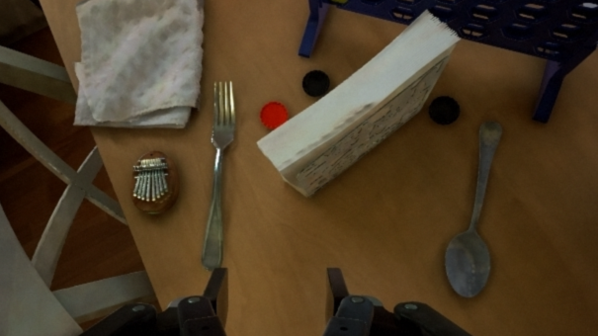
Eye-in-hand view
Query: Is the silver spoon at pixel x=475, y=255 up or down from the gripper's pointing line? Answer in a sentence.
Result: Move the gripper down.
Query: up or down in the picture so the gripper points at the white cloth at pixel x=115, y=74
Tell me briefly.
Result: Up, in its own frame.
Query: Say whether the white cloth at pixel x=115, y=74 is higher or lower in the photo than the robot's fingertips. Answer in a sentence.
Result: In the photo, the white cloth at pixel x=115, y=74 appears higher than the robot's fingertips.
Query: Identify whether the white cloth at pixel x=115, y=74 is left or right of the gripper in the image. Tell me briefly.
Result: Left for the white cloth at pixel x=115, y=74.
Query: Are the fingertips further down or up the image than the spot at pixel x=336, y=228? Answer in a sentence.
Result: The fingertips are further down in the image.
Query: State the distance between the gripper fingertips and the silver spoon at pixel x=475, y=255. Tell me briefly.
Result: approx 293 mm
